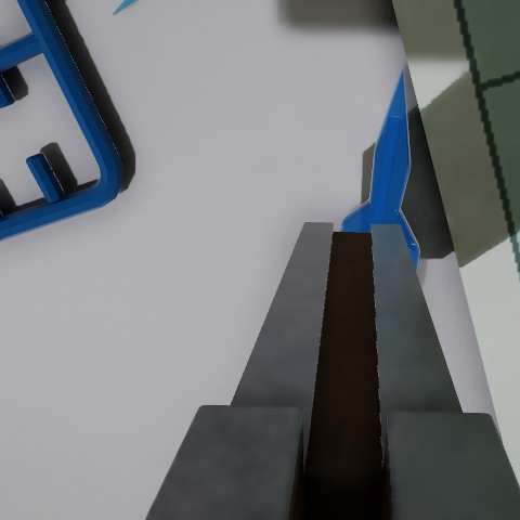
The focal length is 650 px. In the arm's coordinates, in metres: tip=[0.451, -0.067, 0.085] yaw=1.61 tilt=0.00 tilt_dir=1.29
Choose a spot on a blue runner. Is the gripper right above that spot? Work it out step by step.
Blue runner: pixel (35, 14)
Going straight down, the gripper lands at: (352, 256)
Offset right in the picture ≈ -0.041 m
Offset up in the picture ≈ 0.032 m
Picture right, in the arm's axes = (cos(yaw), sin(yaw)) = (cos(1.61), sin(1.61)) = (-0.039, 0.999)
Picture up, in the arm's axes = (-sin(yaw), cos(yaw)) = (-0.999, -0.039)
Move = offset right × picture right + offset up × picture up = -0.041 × (-0.039, 0.999) + 0.032 × (-0.999, -0.039) = (-0.030, -0.042) m
New position = tip + move = (0.451, -0.067) + (-0.030, -0.042) = (0.421, -0.109) m
Length of the move = √((-0.030)² + (-0.042)²) = 0.052 m
Lined up (within 0.02 m)? 0.052 ≥ 0.02, so no
